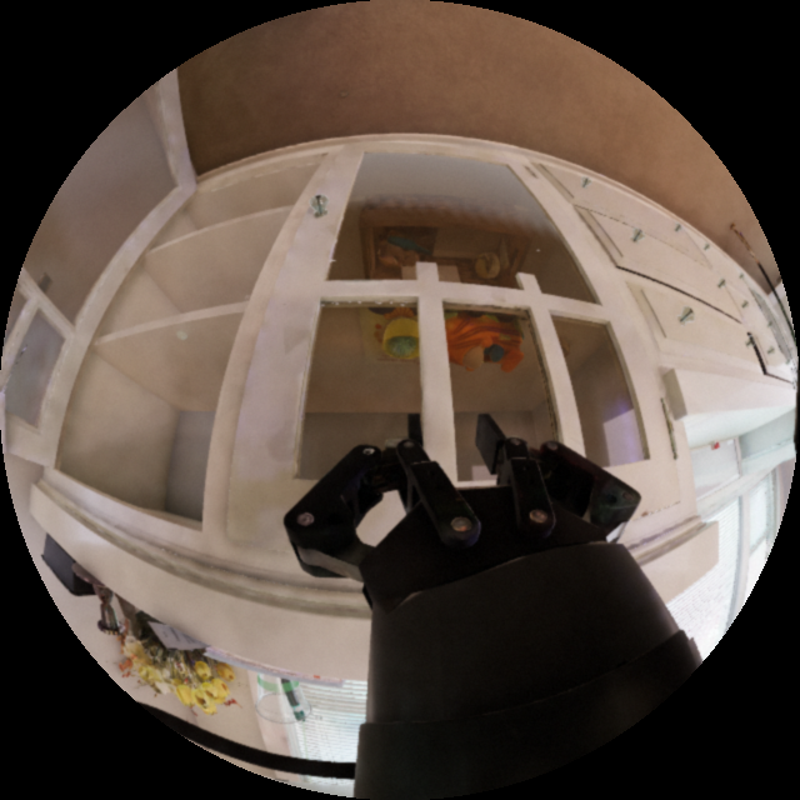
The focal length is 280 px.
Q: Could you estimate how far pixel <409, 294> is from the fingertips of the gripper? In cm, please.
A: 16.5 cm.
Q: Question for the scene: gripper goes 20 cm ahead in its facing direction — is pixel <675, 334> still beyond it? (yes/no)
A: No.
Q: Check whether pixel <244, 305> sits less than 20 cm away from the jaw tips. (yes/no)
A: No.
